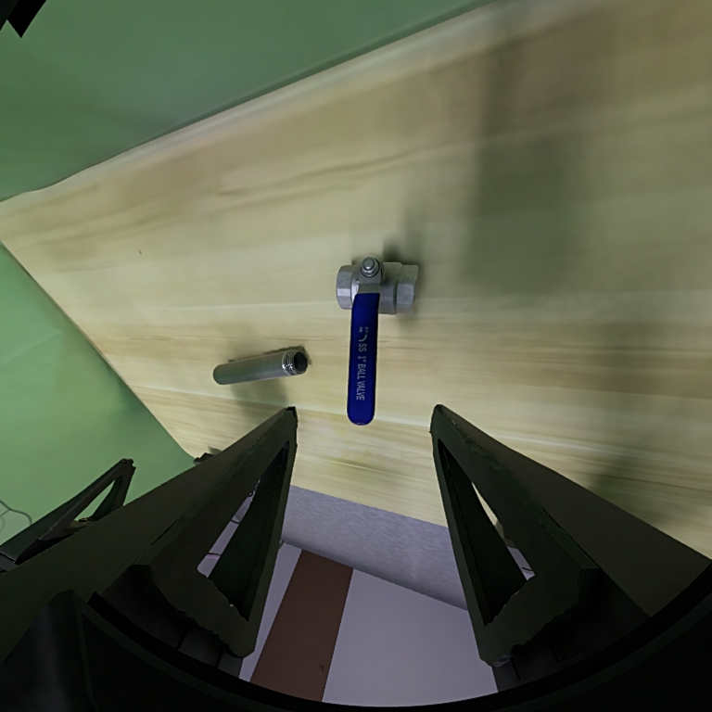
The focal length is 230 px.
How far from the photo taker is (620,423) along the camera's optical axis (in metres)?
0.218

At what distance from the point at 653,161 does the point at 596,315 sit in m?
0.094

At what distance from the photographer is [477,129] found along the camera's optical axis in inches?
5.59

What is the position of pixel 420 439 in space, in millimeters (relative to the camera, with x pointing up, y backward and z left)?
(-116, -316, -89)

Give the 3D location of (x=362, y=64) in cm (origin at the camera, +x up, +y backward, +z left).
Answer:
(18.1, -14.2, -0.4)

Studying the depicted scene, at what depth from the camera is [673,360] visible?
0.582ft

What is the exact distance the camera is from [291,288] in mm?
245

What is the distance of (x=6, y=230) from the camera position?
13.23 inches

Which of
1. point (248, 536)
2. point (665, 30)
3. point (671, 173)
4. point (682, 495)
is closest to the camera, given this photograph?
point (248, 536)

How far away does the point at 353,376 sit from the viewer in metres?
0.142

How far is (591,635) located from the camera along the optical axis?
0.033 meters

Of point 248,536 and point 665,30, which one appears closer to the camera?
point 248,536

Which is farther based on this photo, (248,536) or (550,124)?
(550,124)

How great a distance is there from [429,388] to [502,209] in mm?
175

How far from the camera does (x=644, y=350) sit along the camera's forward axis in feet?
0.590

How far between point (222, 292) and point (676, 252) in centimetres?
39.1

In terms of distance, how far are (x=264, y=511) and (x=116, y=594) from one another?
0.049m

